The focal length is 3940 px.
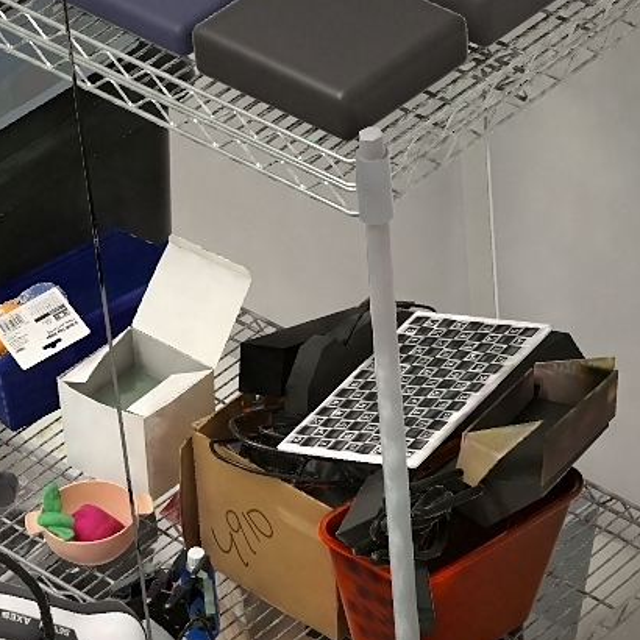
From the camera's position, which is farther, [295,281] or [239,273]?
[295,281]

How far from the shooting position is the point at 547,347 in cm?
462.4

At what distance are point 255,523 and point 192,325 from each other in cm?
34.8

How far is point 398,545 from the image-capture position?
4.21m

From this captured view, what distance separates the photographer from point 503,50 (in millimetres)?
4060

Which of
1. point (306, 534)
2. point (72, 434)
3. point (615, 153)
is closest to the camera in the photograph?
point (306, 534)

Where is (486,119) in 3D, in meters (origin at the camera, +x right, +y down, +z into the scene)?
(0.234, -0.282, 5.546)

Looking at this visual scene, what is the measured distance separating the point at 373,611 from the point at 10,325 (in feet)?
2.20

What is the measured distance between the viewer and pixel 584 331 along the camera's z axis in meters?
5.64

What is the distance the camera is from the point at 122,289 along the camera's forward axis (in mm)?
5121

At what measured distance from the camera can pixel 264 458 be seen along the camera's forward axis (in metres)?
4.63

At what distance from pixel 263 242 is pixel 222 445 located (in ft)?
4.71

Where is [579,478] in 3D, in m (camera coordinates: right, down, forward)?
(0.297, 0.181, 4.498)

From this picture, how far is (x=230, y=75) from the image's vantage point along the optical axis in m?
4.02

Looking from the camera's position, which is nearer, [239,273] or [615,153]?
[239,273]

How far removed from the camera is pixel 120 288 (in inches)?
201.50

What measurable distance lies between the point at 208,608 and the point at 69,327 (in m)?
0.52

